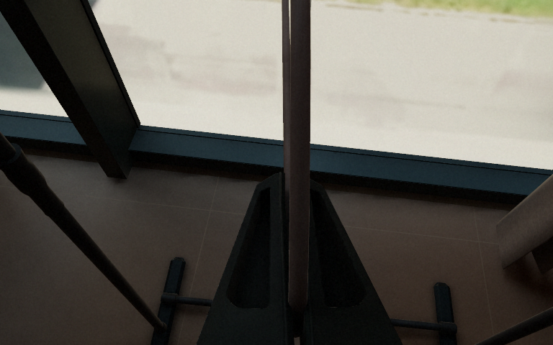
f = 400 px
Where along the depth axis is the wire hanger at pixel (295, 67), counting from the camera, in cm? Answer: 7.2 centimetres
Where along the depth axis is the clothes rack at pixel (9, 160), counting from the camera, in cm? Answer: 39.9 centimetres
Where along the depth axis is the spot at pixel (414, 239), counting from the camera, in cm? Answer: 113.6 centimetres
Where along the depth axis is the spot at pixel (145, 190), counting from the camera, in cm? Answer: 122.2 centimetres
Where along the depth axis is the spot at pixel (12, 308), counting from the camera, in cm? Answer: 102.9 centimetres
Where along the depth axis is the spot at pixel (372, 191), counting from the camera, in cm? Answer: 121.9 centimetres
